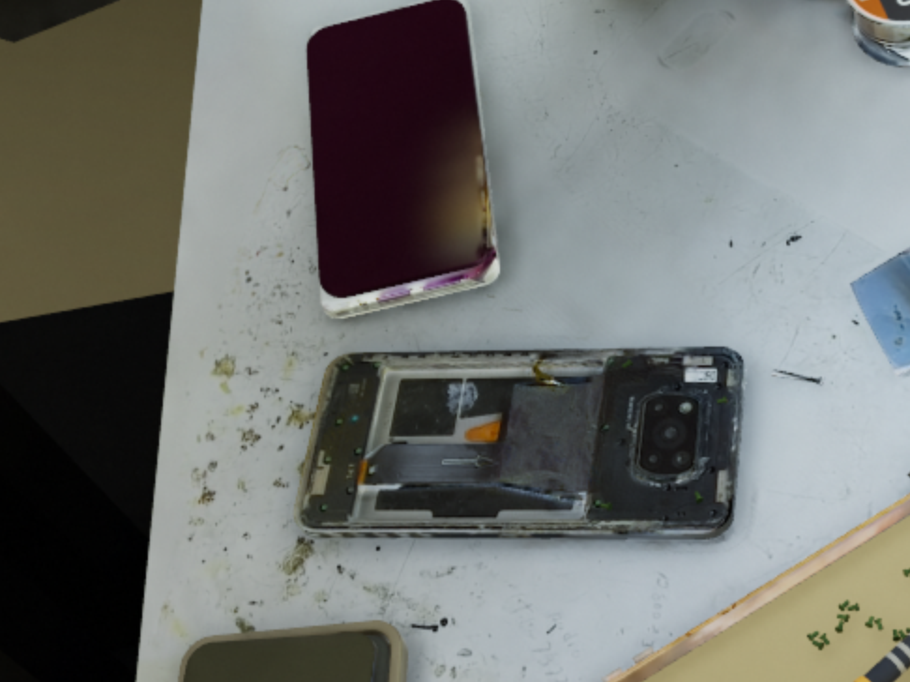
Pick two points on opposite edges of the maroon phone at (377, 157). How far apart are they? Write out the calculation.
True size ≈ 7.4 cm
Edges: (312, 165), (484, 145)
Size in the image = √((484 − 312)² + (165 − 145)²) = 173 px
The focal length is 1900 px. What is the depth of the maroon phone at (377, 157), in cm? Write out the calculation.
Distance = focal length × true size / size in the image = 1900 × 7.4 / 173 = 81.3 cm
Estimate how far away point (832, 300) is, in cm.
72.4
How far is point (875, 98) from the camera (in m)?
0.77
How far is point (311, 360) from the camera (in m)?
0.75
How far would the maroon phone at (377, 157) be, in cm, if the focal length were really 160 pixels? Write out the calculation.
Distance = focal length × true size / size in the image = 160 × 7.4 / 173 = 6.8 cm
